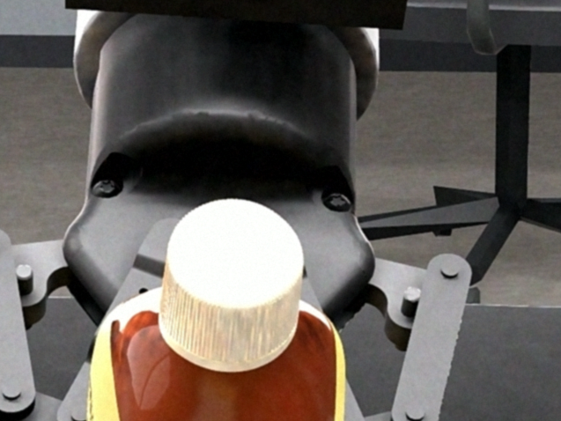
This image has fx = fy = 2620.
Q1. Do you think the point at (202, 248) or the point at (101, 192) is closer to the camera?
[1] the point at (101, 192)
[2] the point at (202, 248)
A1. [2] the point at (202, 248)

Q2. Work out how far the point at (231, 357) is from the camera's viewpoint.
[1] 2255 mm
[2] 1429 mm
[3] 575 mm
[4] 906 mm
A2. [3] 575 mm

Q3. From the camera's point of view, is the point at (124, 125) more than 300 mm away?
[1] Yes
[2] No
A3. [1] Yes

Q4. Checking: how far is the point at (284, 30) from the point at (460, 353)?
[1] 275 mm
[2] 957 mm
[3] 513 mm
A4. [3] 513 mm

Q5. How far back from the lens is the point at (347, 387)?
[1] 2853 mm
[2] 5857 mm
[3] 677 mm
[4] 1390 mm
A5. [3] 677 mm

Q6. how far the point at (231, 357) from the point at (101, 192)
[1] 75 mm
[2] 148 mm
[3] 579 mm
[4] 293 mm
A6. [2] 148 mm

Q7. Need depth of the point at (284, 30) from the camera.
[1] 721 mm
[2] 1149 mm
A7. [1] 721 mm

